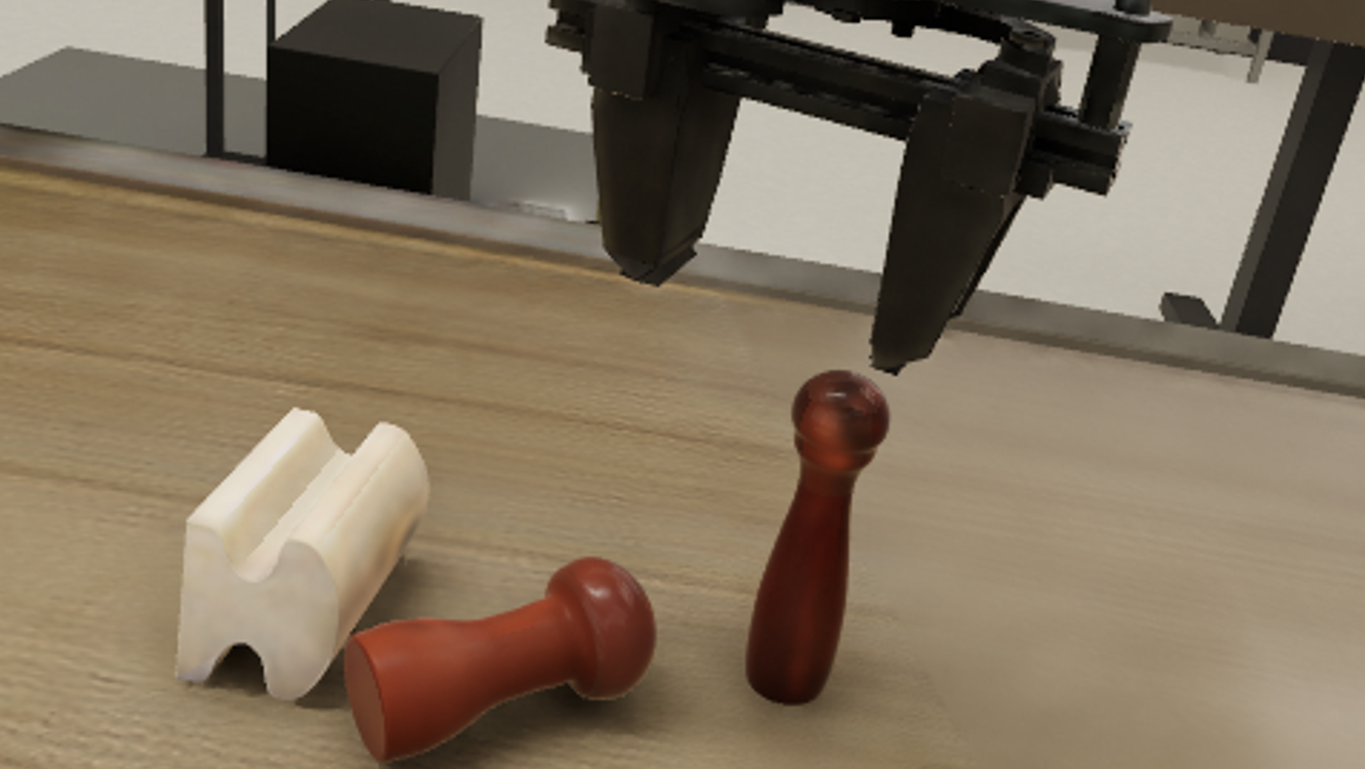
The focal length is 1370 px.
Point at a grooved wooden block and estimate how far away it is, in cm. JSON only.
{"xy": [291, 598], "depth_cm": 25.2}
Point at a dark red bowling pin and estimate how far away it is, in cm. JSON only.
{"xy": [830, 460], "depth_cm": 25.4}
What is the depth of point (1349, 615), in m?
0.342
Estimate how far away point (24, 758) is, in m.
0.237
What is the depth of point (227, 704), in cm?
25.6
